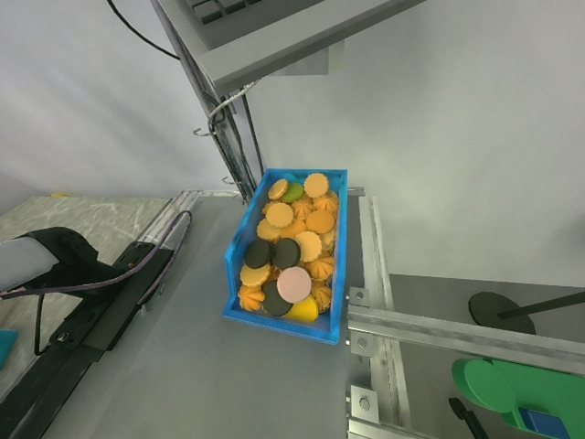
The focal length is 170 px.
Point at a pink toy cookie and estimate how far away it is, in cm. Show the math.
Position in the image: (298, 289)
Endpoints: (291, 268), (298, 302)
Span in pixels = sqrt((298 - 291)**2 + (302 - 268)**2) = 35 px
True span ~ 4.3 cm
Distance from the camera = focal length * true span / span in pixels = 170 * 4.3 / 35 = 20.9 cm
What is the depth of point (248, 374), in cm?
23.8
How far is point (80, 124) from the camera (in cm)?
41.5
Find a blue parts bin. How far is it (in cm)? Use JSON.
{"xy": [336, 178], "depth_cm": 30.6}
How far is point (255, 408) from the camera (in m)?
0.217
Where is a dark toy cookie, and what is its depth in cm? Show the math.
Position in the image: (284, 248)
Endpoints: (286, 237), (286, 268)
Span in pixels = 268 - 237 = 31 px
True span ~ 4.2 cm
Distance from the camera = focal length * true span / span in pixels = 170 * 4.2 / 31 = 23.0 cm
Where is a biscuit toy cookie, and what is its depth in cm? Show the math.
Position in the image: (278, 188)
Endpoints: (269, 198), (286, 181)
Span in pixels = sqrt((286 - 269)**2 + (198 - 181)**2) = 24 px
True span ~ 4.4 cm
Distance from the camera = focal length * true span / span in pixels = 170 * 4.4 / 24 = 31.2 cm
